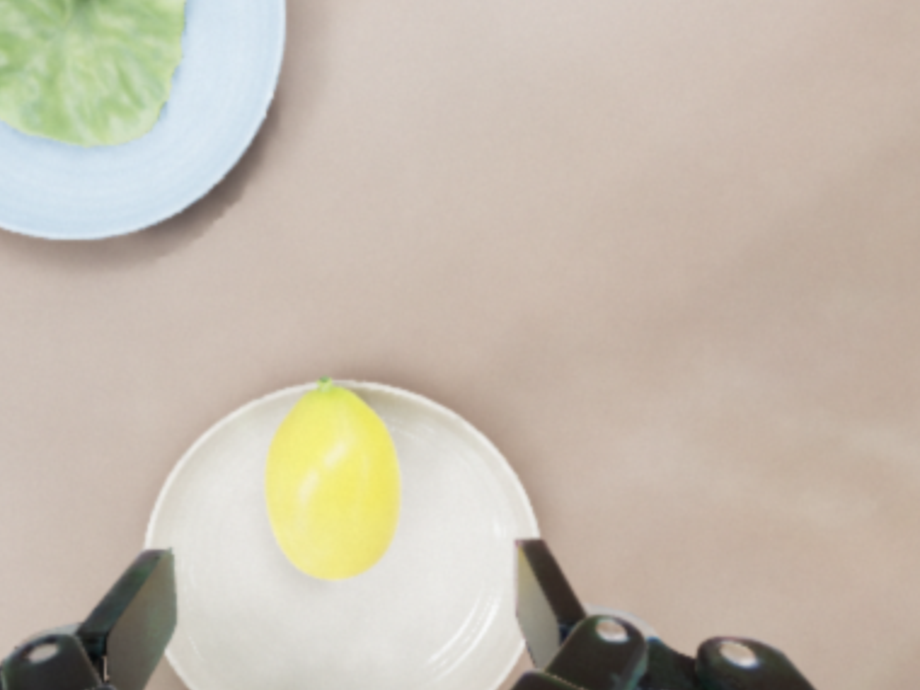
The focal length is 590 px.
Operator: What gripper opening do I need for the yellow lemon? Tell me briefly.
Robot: The yellow lemon has a width of 2.4 inches.
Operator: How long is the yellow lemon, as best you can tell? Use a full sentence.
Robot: Measured end to end, the yellow lemon is approximately 3.4 inches.
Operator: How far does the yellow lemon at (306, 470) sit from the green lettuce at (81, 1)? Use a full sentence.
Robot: The direct distance between the green lettuce at (81, 1) and the yellow lemon at (306, 470) works out to 9.5 inches.
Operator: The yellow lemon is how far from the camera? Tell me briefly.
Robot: The yellow lemon is at a depth of 9.7 inches.
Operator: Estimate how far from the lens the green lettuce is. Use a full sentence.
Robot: The camera is separated from the green lettuce by 10.9 inches.
